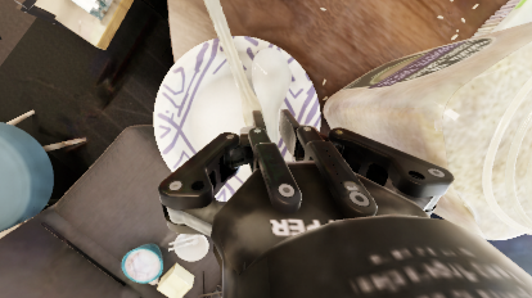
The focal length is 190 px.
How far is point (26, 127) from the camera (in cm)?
123.1
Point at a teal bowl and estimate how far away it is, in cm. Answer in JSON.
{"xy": [153, 249], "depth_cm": 89.5}
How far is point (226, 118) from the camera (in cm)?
20.3
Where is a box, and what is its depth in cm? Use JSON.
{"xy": [167, 283], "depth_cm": 102.4}
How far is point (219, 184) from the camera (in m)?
0.112
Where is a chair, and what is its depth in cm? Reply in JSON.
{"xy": [17, 185], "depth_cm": 82.8}
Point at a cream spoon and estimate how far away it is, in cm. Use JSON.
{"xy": [265, 72], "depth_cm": 15.6}
